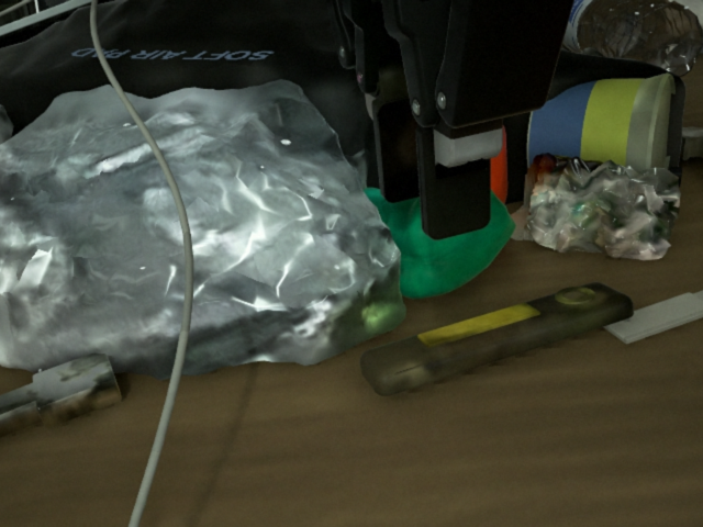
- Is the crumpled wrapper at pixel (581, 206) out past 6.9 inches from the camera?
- Yes.
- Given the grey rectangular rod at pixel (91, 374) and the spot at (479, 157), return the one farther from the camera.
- That would be the grey rectangular rod at pixel (91, 374).
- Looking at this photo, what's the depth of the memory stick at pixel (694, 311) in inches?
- That's 10.8 inches.
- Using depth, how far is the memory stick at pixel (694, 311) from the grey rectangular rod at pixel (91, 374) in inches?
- I'd say 9.5 inches.
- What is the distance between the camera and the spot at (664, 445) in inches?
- 8.6 inches, roughly.
